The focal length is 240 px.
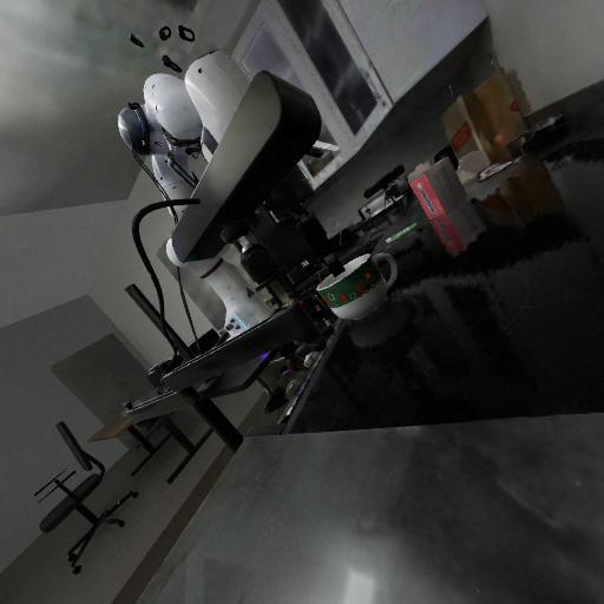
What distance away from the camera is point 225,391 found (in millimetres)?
602

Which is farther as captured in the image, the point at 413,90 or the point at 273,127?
the point at 413,90

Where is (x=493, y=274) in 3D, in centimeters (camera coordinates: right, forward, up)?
(25.0, 31.4, 3.6)

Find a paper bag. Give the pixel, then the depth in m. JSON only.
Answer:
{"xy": [466, 125], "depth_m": 1.009}

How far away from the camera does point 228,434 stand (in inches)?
58.01

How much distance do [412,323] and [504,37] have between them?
3.880 ft

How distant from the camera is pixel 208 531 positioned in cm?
23.1

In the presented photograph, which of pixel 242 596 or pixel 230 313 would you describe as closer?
pixel 242 596

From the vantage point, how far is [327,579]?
5.59 inches

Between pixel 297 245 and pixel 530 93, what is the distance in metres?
1.460

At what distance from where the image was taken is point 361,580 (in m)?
0.132

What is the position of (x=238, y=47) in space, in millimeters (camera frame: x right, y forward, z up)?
(-374, 1430, 1507)

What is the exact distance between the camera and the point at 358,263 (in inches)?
19.71

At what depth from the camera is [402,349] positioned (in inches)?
11.59

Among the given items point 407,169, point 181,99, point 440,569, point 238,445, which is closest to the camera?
point 440,569

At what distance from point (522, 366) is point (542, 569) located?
125mm

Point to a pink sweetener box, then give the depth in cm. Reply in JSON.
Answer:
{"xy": [438, 179], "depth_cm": 79.8}

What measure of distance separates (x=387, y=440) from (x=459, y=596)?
91mm

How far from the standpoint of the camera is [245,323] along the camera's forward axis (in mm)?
826
